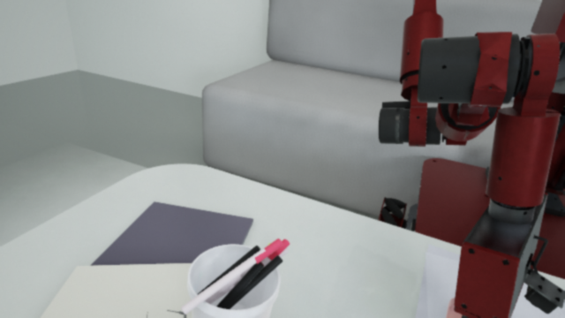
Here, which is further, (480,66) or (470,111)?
(470,111)

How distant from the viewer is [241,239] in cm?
56.1

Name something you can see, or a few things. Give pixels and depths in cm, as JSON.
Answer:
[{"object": "black pens", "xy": [256, 273], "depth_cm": 32.5}]

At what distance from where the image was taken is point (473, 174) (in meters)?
1.071

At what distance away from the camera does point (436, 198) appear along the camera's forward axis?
0.927m

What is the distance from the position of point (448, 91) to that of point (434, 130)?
29.6 centimetres

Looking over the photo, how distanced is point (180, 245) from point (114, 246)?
0.096 meters

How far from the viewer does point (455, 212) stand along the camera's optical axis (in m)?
0.874

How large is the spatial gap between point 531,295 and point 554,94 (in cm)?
73.1

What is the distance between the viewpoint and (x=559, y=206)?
914 mm

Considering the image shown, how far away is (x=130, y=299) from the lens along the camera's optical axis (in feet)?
1.400

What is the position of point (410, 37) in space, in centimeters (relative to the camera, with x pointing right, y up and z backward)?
(23.7, 22.6, -64.9)

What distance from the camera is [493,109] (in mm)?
435

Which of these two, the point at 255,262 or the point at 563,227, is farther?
the point at 563,227

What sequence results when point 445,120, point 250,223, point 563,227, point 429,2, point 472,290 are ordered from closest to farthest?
point 472,290 < point 445,120 < point 250,223 < point 429,2 < point 563,227

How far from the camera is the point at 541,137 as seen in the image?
0.297 metres

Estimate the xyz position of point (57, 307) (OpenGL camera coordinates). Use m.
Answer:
(-0.263, -0.174, -0.409)

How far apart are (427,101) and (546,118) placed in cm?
9.4
